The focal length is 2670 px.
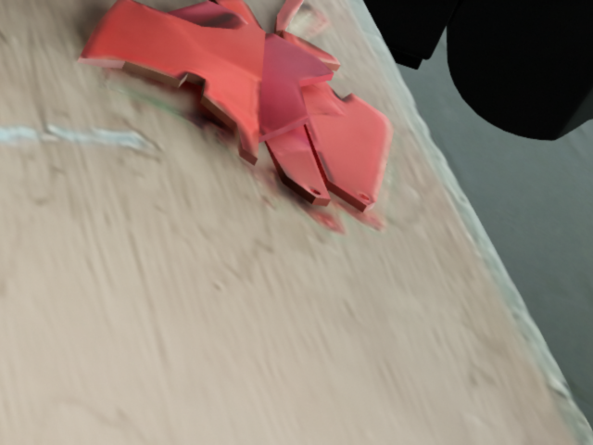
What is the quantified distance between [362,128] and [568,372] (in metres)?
1.822

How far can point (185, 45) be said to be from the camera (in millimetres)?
558

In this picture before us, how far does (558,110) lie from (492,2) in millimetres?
67

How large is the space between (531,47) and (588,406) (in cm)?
116.1

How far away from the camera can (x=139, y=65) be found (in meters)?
0.542

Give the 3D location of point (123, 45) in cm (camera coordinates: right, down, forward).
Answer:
(-3.5, -3.6, 54.6)

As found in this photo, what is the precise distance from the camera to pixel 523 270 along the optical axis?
2517 millimetres

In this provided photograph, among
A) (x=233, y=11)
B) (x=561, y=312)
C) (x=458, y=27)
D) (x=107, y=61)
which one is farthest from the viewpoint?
(x=561, y=312)

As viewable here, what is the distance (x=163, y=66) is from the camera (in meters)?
0.546

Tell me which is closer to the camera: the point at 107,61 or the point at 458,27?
the point at 107,61

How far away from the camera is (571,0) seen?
120.3 centimetres

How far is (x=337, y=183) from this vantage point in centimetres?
54.7

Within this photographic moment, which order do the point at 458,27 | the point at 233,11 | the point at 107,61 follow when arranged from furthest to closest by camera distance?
1. the point at 458,27
2. the point at 233,11
3. the point at 107,61

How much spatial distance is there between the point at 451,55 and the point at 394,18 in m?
0.033

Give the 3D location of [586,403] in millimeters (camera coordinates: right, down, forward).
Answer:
(255, 159, 2347)

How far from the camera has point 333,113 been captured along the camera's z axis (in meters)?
0.578

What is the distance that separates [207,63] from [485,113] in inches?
27.33

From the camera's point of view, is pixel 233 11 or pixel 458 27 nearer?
pixel 233 11

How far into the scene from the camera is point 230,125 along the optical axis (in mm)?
539

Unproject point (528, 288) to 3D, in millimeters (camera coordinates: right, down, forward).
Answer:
(216, 62, 2488)

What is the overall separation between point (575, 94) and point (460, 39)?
6.1 centimetres

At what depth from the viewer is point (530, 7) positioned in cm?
120.6

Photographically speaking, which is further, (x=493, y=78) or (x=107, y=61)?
(x=493, y=78)
